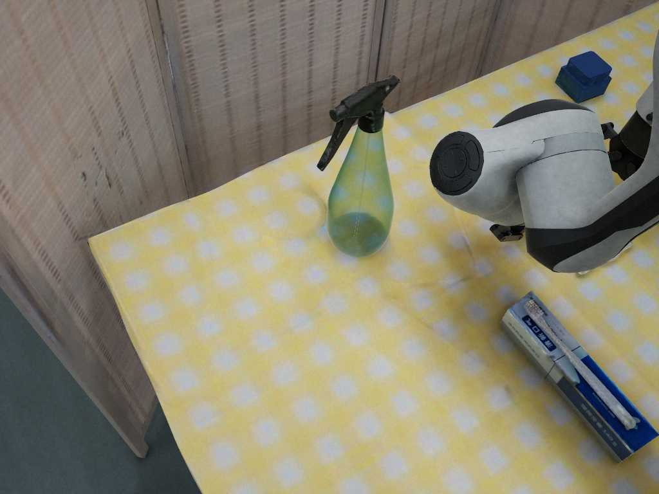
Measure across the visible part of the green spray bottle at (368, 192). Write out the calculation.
Physical size ≈ 8.4 cm
Edge pixels: (331, 188), (393, 196)
Apparent size = √((393 − 331)² + (196 − 188)²) = 63 px
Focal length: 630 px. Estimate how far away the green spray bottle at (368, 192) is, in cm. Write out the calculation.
Distance = focal length × physical size ÷ apparent size = 630 × 8.4 ÷ 63 = 84.0 cm
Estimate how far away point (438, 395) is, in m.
0.815
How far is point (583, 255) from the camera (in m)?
0.628
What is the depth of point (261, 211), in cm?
97.1
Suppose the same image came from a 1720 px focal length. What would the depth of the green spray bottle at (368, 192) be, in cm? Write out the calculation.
Distance = focal length × physical size ÷ apparent size = 1720 × 8.4 ÷ 63 = 229.3 cm
